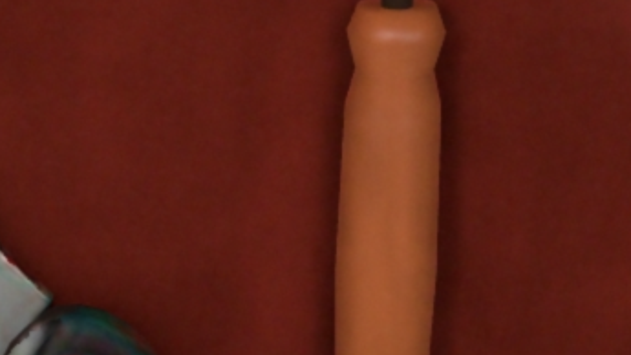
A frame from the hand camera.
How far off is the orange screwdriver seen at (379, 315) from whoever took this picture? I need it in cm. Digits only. 18.9
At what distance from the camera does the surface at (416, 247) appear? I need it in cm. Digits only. 18.5
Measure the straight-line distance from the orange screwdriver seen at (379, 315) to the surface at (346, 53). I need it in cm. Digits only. 4.3
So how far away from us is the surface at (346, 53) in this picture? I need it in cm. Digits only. 18.7
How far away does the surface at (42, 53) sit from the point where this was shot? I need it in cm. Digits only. 18.1
